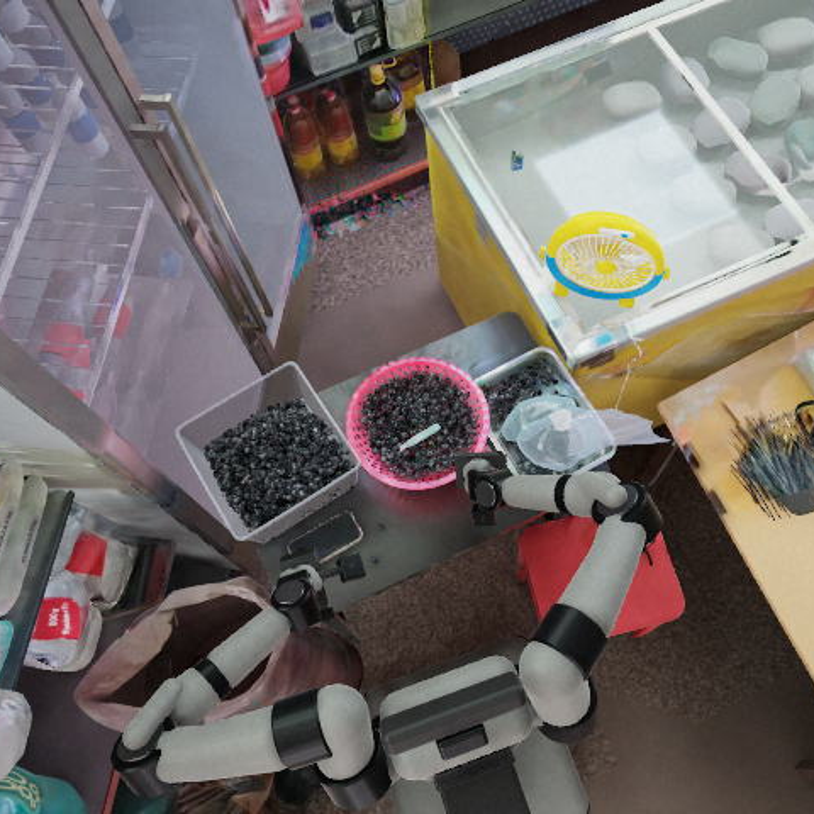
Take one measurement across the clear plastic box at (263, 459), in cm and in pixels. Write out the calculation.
Physical size ≈ 30.3 cm
Opposite edges: (207, 493), (332, 418)
Apparent size = sqrt((332 - 207)^2 + (493 - 418)^2) = 146 px
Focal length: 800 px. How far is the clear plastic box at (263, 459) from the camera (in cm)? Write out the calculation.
Distance from the camera = focal length * physical size / apparent size = 800 * 30.3 / 146 = 166.0 cm
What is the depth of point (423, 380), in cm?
183.1
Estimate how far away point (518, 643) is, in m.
2.181
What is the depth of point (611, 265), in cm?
166.6
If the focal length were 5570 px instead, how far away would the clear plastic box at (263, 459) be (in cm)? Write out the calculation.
Distance from the camera = focal length * physical size / apparent size = 5570 * 30.3 / 146 = 1156.0 cm
